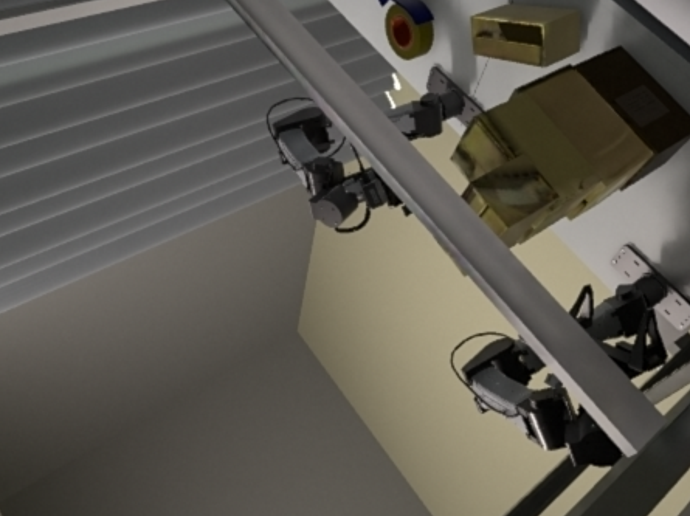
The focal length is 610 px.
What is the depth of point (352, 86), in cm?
77.4
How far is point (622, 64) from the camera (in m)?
1.047
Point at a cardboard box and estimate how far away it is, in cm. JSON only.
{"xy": [574, 110], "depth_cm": 95.8}
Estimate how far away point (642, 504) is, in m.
0.567
